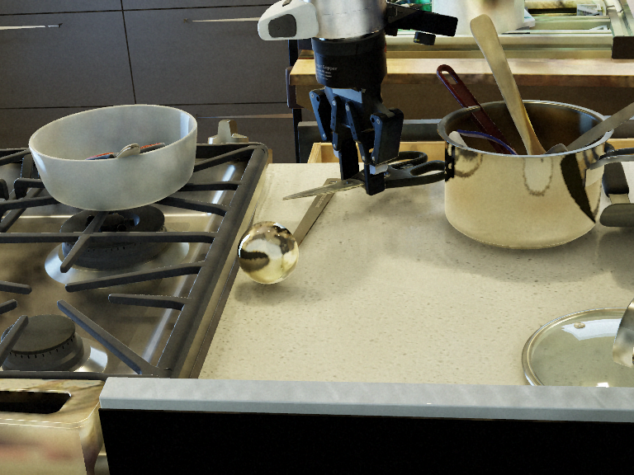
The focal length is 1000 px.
Operator: Tell me the distance from the viewpoint to the steel ladle at (260, 245). Measure in mm.
Robot: Maybe 926 millimetres.
Operator: Pick the farther one: the surface at (44, 406) or the black turner spatula at (615, 191).
Robot: Looks like the black turner spatula at (615, 191).
Operator: Give me the depth of the surface at (192, 264). Measure in mm.
Robot: It's 905 millimetres away.
Operator: Say the depth of the bowl at (165, 173). Measure in mm.
Robot: 1013 millimetres or so.
Operator: What's the as-the-crow-flies distance from the bowl at (165, 173) to the surface at (213, 238) in mm?
Robot: About 102 millimetres apart.
Operator: Find the distance between the surface at (290, 13) and the camera. Measure in mm.
Robot: The depth is 999 millimetres.
